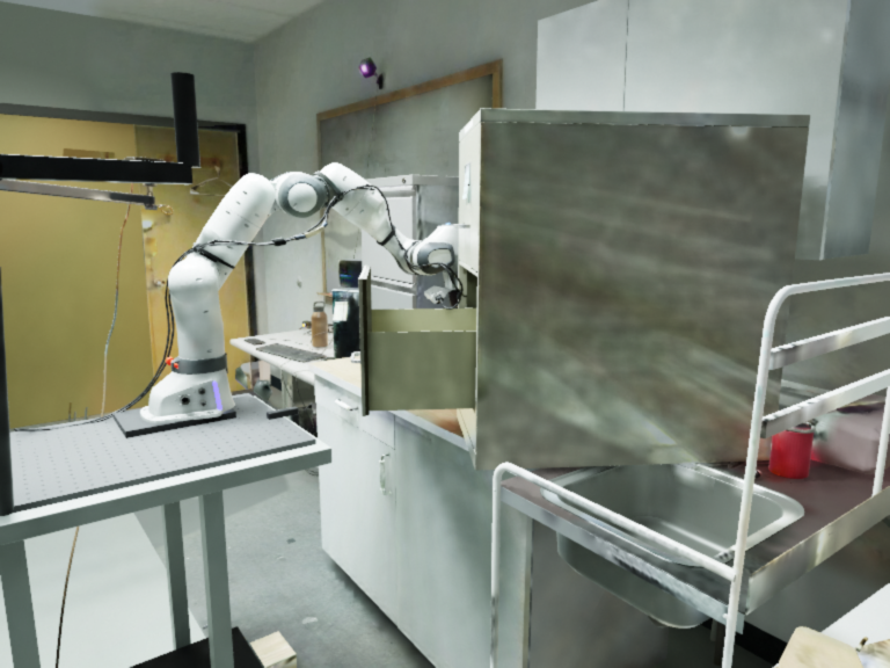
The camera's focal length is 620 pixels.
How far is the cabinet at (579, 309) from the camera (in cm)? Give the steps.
True span ≈ 76.9 cm
Opposite edges: (576, 467), (583, 110)
Span in pixels = √((583 - 576)² + (467 - 110)²) = 357 px
Distance from the camera = focal length · true span / span in pixels = 620 · 76.9 / 357 = 133.6 cm
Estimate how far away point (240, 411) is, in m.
1.637
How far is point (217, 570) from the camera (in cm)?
133.8
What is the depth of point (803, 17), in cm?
148.0
